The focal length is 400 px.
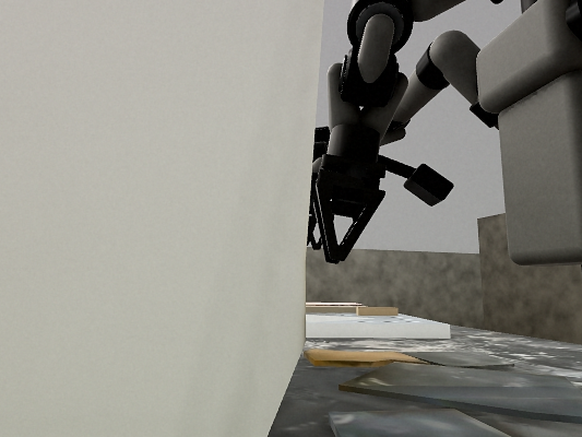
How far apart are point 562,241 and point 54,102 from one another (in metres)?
0.670

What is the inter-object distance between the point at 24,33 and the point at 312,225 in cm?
63.3

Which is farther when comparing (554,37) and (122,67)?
(554,37)

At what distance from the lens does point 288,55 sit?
0.400 ft

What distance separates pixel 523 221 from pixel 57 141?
71.7 centimetres

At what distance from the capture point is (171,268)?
8.5 centimetres

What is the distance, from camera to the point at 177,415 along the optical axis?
7.2cm

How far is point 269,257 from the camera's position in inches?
3.74

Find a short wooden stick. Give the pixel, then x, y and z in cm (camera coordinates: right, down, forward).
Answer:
(358,309), at (7.5, 10.1, 44.7)

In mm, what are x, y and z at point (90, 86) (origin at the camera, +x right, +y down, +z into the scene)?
(-58, -38, 115)

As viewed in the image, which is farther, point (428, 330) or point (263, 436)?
point (428, 330)

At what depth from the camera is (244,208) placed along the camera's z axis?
3.72 inches

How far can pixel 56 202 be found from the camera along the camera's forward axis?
0.096 metres

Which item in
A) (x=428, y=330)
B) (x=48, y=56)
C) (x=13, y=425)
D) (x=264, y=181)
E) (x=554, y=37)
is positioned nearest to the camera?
(x=13, y=425)

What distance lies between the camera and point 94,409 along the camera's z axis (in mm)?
73

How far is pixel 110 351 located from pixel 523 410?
13.9 cm

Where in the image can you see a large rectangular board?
(394, 326)

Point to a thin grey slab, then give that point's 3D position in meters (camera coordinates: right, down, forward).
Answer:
[554,396], at (0.105, 0.071, 0.161)

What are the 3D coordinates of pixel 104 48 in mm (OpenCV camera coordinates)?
(-57, -52, 123)

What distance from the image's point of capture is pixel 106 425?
71 mm
